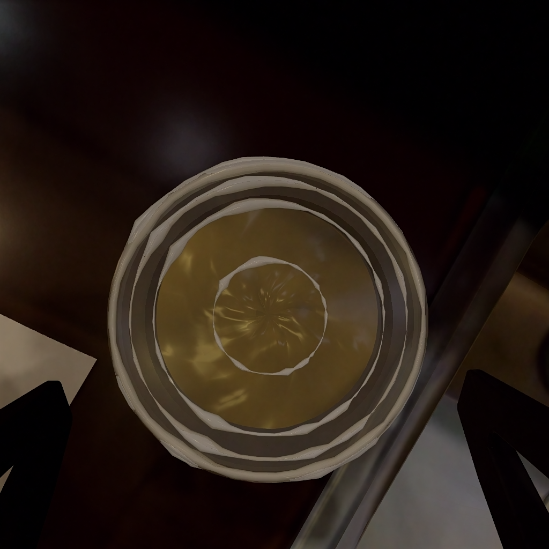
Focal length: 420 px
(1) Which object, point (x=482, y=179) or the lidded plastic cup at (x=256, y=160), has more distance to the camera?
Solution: point (x=482, y=179)
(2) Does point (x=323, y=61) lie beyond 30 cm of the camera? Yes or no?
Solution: no
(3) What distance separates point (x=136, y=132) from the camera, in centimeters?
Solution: ~20 cm
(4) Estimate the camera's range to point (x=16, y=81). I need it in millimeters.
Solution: ~202 mm
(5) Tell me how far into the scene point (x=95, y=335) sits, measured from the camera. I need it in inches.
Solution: ~8 in
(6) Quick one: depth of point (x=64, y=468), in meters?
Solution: ~0.19 m
